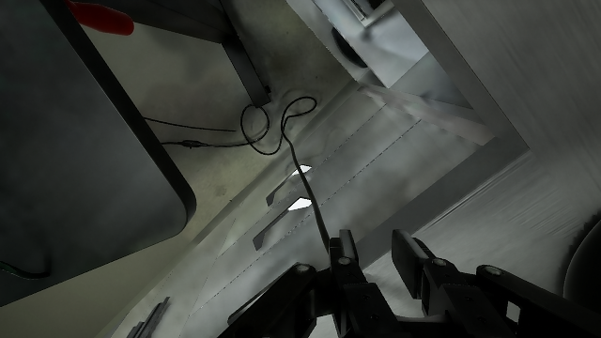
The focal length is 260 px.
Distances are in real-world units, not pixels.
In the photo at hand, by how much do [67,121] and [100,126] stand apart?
0.022m

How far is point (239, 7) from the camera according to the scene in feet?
3.128

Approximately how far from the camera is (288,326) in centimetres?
9.0

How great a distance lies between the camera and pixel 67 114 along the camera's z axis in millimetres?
168

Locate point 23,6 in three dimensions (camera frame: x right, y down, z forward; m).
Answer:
(-0.157, -0.092, 0.146)

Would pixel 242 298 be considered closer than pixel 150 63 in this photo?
Yes

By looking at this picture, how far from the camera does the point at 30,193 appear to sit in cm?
19.1

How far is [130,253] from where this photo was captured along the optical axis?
211 millimetres

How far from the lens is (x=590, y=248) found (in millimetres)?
198

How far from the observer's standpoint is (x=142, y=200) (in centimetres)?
19.2

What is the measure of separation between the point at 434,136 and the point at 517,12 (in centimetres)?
20.0

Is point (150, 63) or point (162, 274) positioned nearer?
point (150, 63)

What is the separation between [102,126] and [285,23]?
0.957 m

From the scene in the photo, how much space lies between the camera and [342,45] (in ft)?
2.740

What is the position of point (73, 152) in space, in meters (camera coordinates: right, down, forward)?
(-0.158, -0.011, 0.178)

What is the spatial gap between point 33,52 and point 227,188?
1102mm

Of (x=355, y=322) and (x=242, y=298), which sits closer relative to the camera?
(x=355, y=322)
